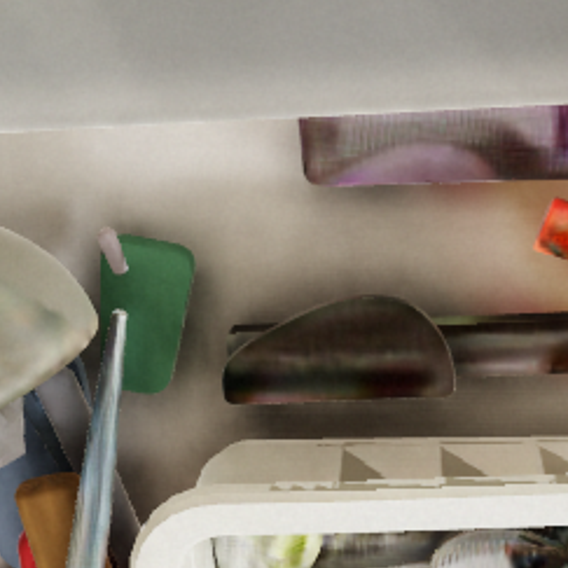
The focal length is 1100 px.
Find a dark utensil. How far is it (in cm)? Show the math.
Location: (372, 363)
Endpoints: (412, 304), (416, 399)
Span in the image = √((416 − 412)² + (399 − 304)²) = 95 px
Actual span ≈ 2.0 cm
Distance = focal length × actual span / span in the image = 1100 × 2.0 / 95 = 23.2 cm
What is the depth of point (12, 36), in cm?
9.8
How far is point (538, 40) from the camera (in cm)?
9.6
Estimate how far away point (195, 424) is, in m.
0.252
